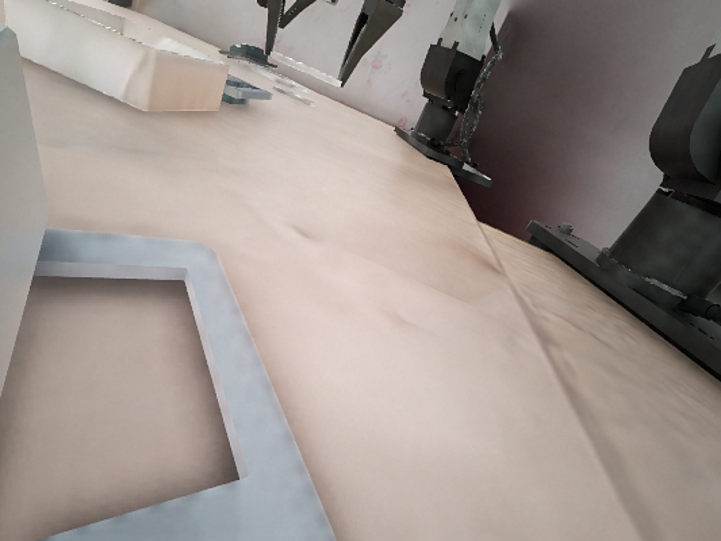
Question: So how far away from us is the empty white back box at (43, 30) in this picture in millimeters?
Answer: 191

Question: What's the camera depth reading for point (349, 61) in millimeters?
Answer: 315

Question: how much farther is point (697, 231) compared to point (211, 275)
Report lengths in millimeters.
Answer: 141

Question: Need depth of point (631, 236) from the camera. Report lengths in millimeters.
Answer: 258

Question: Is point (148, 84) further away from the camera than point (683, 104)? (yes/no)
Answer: No

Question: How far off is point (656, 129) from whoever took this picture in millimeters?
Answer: 260

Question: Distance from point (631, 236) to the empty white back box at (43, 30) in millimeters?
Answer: 375

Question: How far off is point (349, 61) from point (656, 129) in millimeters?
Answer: 236

